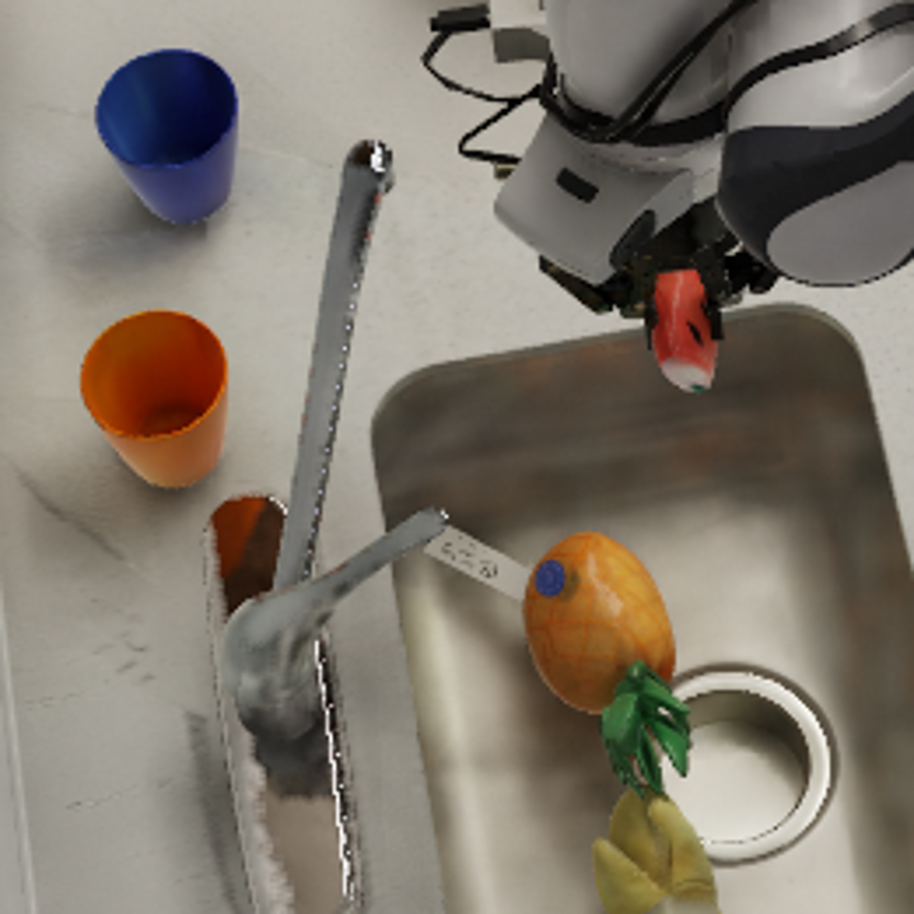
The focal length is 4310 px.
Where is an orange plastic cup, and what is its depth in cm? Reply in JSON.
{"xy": [176, 393], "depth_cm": 231.8}
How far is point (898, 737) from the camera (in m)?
2.334
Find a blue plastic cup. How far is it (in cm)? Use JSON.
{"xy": [155, 96], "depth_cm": 238.2}
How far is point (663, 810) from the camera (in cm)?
224.8
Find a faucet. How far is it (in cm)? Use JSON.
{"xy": [271, 667], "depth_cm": 213.2}
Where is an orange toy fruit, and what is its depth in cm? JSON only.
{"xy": [569, 632], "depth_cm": 231.8}
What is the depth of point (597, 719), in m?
2.372
